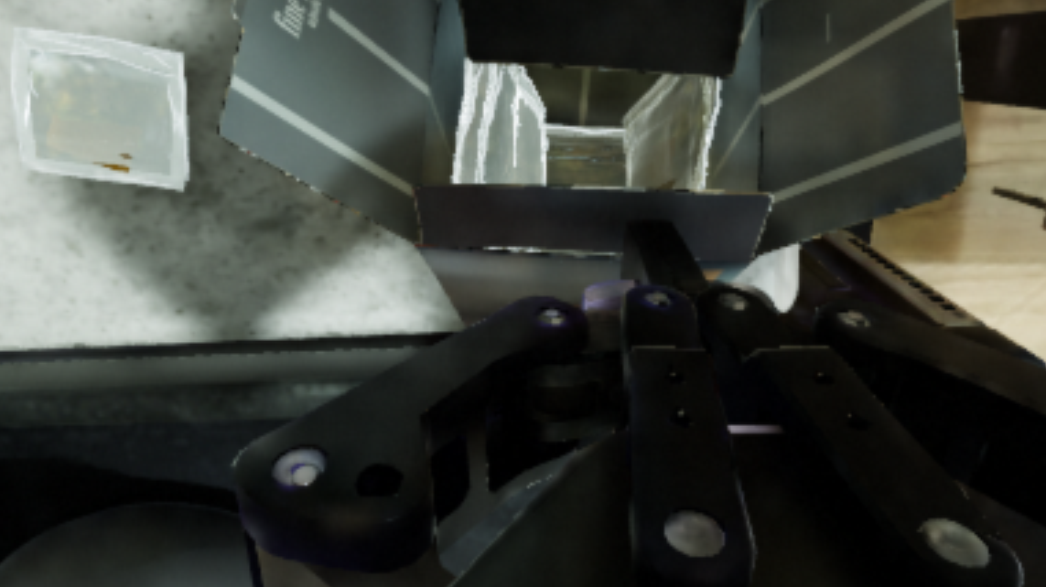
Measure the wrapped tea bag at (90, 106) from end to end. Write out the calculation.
Actual size: about 7.7 cm
Edge pixels: (11, 96), (186, 119)
Apparent size = sqrt((186 - 11)^2 + (119 - 96)^2) = 177 px
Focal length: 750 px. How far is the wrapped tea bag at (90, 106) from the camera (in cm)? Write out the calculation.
Distance = focal length * actual size / apparent size = 750 * 7.7 / 177 = 32.6 cm
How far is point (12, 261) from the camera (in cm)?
36.3
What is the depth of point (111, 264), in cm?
36.1
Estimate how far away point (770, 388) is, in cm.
9.8
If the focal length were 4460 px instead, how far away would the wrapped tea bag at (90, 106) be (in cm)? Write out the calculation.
Distance = focal length * actual size / apparent size = 4460 * 7.7 / 177 = 194.0 cm
